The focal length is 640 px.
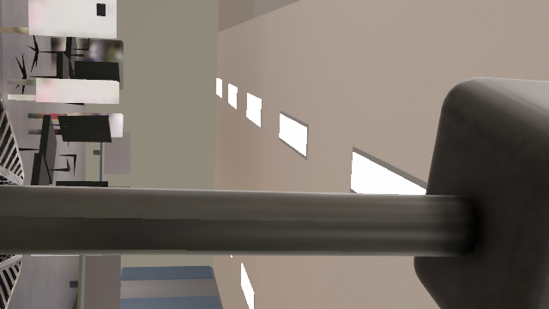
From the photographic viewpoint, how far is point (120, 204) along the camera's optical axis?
168 millimetres

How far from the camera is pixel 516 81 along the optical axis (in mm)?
208

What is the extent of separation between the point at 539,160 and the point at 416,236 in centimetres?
4.0

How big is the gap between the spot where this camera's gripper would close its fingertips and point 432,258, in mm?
138

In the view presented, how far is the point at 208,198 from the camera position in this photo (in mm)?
174

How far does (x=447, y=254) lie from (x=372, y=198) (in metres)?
0.029

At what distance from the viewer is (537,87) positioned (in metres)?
0.203

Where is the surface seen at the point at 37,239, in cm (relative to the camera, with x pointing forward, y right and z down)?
(16.3, -6.0, 2.2)

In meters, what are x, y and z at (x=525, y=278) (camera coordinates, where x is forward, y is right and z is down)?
(0.165, 0.064, 0.032)

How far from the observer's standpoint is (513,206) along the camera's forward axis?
0.170 m

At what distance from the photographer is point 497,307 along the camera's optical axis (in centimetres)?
17.6

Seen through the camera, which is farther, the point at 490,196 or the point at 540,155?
the point at 490,196

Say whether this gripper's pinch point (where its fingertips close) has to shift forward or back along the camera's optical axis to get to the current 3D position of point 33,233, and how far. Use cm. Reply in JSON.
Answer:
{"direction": "back", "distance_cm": 3.2}

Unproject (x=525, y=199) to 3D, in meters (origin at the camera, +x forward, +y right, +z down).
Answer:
(0.164, 0.064, 0.012)

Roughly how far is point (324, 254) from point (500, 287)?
0.159 ft

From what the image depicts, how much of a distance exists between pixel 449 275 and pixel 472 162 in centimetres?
3.8

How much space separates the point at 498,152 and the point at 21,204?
0.419ft

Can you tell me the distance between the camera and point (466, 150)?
0.643ft

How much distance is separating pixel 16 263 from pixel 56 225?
29 mm

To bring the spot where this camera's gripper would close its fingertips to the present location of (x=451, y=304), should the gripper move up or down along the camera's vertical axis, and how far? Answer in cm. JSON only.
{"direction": "down", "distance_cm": 2.8}

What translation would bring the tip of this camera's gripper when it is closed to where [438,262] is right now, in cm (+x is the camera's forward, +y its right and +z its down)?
(1.8, 13.6, 1.6)

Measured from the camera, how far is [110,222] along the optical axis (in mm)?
166

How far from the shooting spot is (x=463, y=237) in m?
0.185
